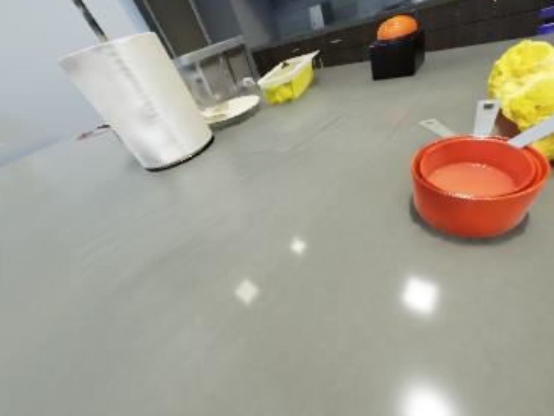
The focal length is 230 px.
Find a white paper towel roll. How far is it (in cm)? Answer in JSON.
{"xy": [169, 116], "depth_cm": 44.6}
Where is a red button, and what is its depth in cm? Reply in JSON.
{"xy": [397, 41], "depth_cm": 50.3}
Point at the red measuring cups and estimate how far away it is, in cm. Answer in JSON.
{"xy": [464, 209], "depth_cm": 17.2}
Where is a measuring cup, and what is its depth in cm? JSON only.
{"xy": [443, 163], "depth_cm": 23.1}
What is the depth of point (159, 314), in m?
0.215
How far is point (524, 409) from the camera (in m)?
0.116
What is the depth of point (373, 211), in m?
0.244
